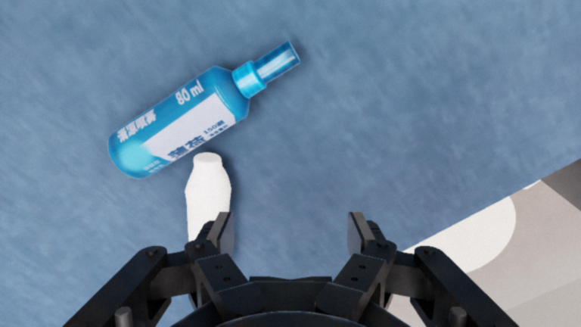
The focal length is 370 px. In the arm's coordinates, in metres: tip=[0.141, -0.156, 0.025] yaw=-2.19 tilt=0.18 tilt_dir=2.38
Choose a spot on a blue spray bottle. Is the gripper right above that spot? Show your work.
Blue spray bottle: at (131, 155)
Where the gripper would land: (294, 144)
Gap right in the image ≈ -0.122 m
Gap up in the image ≈ 0.008 m, after correcting for the viewing angle (in raw pixels, the point is below the landing spot)
Image right, in the arm's axes = (cos(yaw), sin(yaw)) = (cos(-2.19), sin(-2.19)) = (-0.580, -0.814)
Image up, in the arm's axes = (-sin(yaw), cos(yaw)) = (0.814, -0.580)
Move = gap right × image right + gap up × image up = -0.122 × (-0.580, -0.814) + 0.008 × (0.814, -0.580) = (0.077, 0.095) m
Target = tip + move = (0.141, -0.156) + (0.077, 0.095) = (0.218, -0.061) m
Length of the move = √(0.077² + 0.095²) = 0.122 m
Lined up (within 0.02 m)? 0.122 ≥ 0.02, so no
